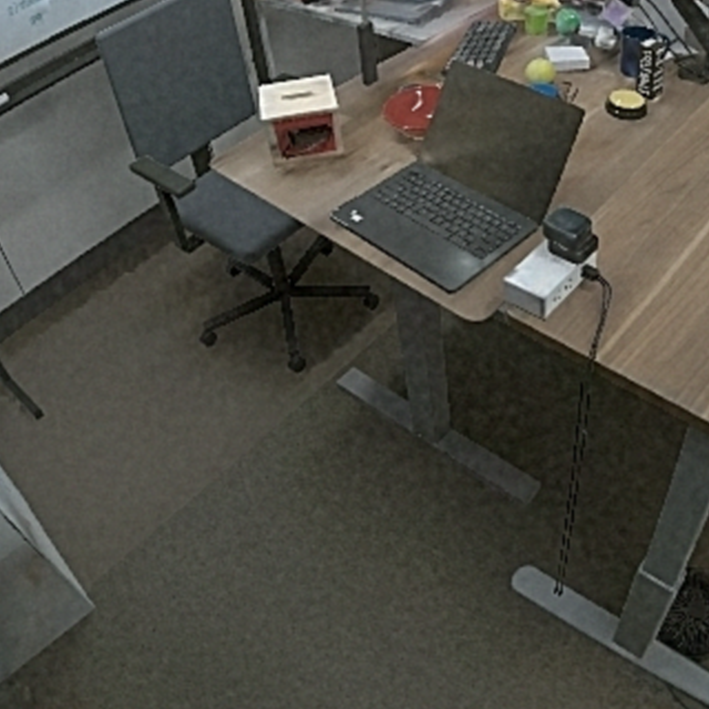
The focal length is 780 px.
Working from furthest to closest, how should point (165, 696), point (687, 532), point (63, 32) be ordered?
point (63, 32) > point (165, 696) > point (687, 532)

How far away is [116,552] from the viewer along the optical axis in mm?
1928

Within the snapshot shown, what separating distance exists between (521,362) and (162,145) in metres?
1.17

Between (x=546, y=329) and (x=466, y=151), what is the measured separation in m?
0.46

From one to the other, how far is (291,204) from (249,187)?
118 mm

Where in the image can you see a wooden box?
(311, 122)

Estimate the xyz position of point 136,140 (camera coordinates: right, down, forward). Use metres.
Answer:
(-0.595, -0.567, 2.000)

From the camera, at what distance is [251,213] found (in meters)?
2.03

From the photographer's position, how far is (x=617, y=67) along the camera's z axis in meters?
1.64

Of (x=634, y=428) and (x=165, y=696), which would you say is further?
(x=634, y=428)

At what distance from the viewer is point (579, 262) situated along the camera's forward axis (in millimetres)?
1067

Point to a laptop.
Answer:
[457, 202]

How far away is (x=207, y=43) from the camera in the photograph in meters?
2.01

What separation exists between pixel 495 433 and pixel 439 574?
0.43 m

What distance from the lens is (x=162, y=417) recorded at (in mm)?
2219

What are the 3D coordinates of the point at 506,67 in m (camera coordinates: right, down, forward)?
(0.349, -0.659, 1.692)

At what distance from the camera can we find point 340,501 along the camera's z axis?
1.95 metres

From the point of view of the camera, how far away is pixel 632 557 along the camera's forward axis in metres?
1.71

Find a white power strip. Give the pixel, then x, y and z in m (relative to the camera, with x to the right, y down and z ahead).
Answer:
(539, 286), at (0.256, -0.092, 1.059)
